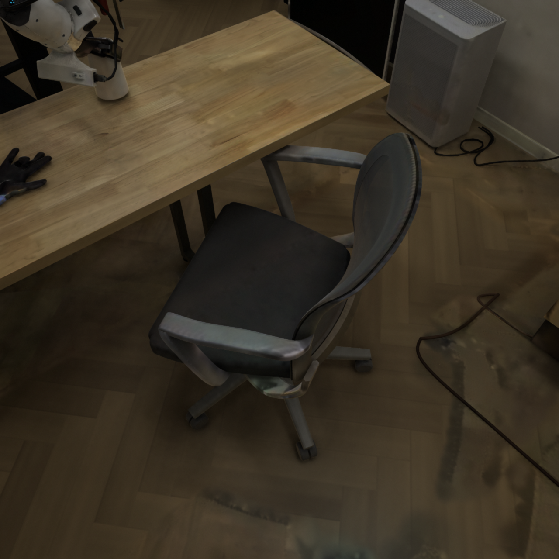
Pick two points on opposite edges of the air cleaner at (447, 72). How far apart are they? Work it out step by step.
Actual size ≈ 38.5 cm
Endpoints: (395, 54), (484, 85)
Apparent size = √((484 - 395)² + (85 - 54)²) = 94 px
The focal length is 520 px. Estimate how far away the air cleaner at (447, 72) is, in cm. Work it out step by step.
Depth = focal length · actual size / apparent size = 520 · 38.5 / 94 = 213.0 cm
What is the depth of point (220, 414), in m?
1.561
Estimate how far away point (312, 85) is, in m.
1.396
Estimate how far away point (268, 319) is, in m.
1.227
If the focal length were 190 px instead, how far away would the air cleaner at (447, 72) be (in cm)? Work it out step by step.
Depth = focal length · actual size / apparent size = 190 · 38.5 / 94 = 77.8 cm
